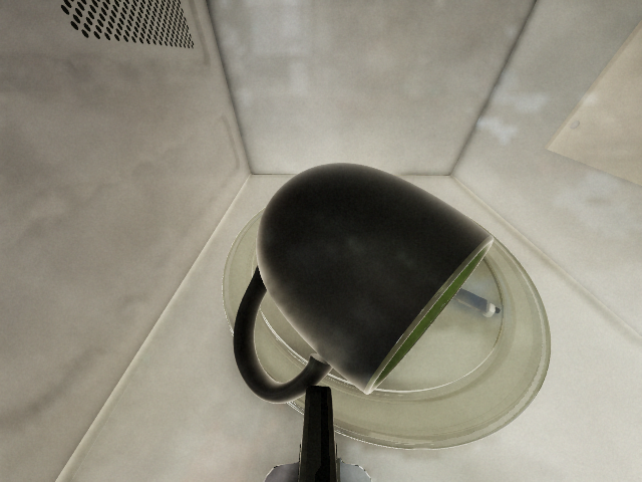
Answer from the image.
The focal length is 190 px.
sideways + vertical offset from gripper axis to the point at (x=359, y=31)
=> right by 1.7 in, then up by 10.9 in
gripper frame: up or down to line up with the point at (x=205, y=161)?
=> up
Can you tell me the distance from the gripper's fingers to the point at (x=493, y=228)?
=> roughly 10.3 in
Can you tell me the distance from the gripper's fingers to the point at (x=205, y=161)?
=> roughly 9.1 in
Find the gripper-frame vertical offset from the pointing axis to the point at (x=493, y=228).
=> up by 2.3 in
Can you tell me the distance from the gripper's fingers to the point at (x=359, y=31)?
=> roughly 13.3 in
